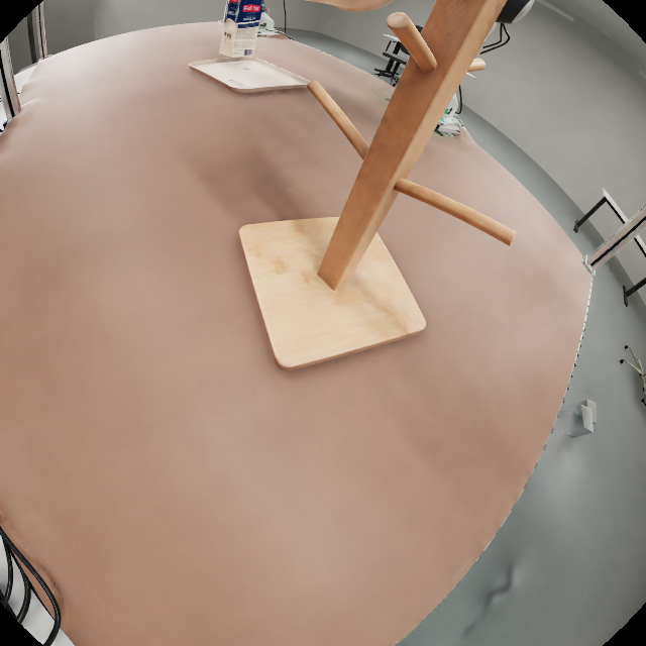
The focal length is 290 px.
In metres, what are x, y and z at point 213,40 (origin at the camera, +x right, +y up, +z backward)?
(-0.448, 1.155, -0.747)

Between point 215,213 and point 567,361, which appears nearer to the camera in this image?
point 215,213

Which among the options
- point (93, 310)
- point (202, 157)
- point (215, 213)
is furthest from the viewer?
point (202, 157)

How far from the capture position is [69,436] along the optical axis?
0.164 m

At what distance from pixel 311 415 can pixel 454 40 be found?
269mm

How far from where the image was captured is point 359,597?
0.543 ft

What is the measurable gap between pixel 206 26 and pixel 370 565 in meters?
2.138

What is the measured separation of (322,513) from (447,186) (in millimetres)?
550

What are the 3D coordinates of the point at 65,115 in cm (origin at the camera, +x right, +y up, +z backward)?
(-55.8, 44.9, -34.3)

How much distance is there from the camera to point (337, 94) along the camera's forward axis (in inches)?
23.30

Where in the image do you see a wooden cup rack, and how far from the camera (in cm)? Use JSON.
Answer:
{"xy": [300, 284], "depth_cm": 27.3}

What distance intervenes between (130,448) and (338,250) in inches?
9.22

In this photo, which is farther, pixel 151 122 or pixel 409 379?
pixel 151 122

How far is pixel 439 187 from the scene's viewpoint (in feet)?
1.535

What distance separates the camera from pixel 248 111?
441 mm

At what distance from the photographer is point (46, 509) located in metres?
0.127

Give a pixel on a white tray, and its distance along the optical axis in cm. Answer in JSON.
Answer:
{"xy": [228, 70], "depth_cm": 54.8}

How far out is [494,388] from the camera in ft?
0.965

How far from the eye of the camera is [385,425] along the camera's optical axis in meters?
0.243
